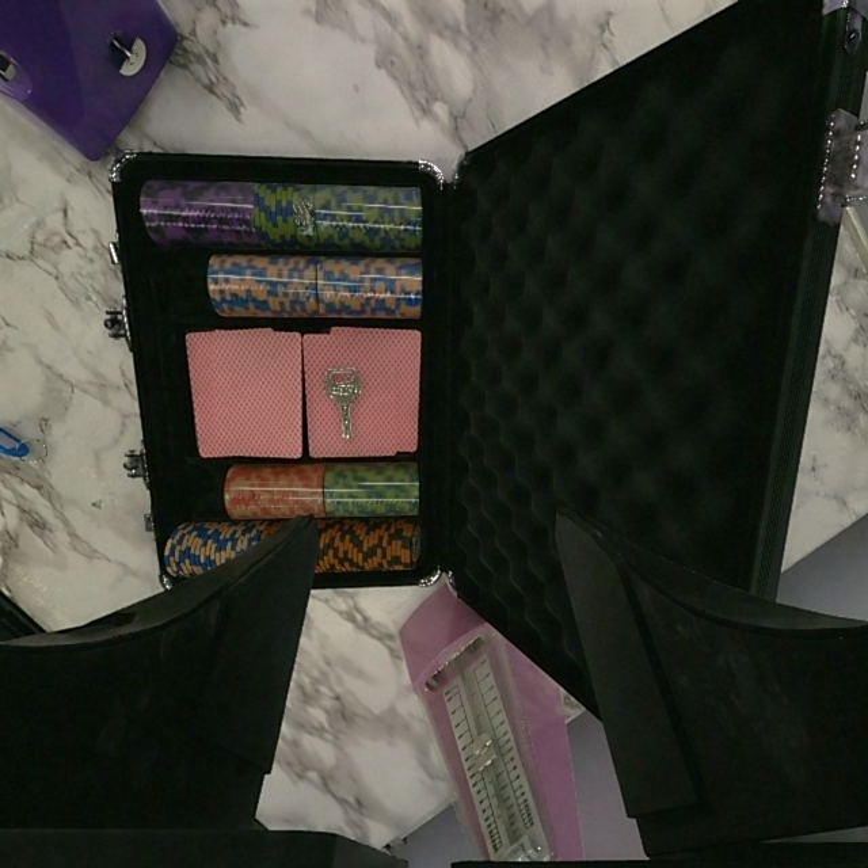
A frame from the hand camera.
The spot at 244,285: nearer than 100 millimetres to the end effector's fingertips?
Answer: no
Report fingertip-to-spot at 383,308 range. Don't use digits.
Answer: two hundred six millimetres
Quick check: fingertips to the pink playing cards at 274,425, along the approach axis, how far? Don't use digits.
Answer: one hundred fifty-five millimetres
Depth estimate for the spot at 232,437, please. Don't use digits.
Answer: three hundred forty-three millimetres
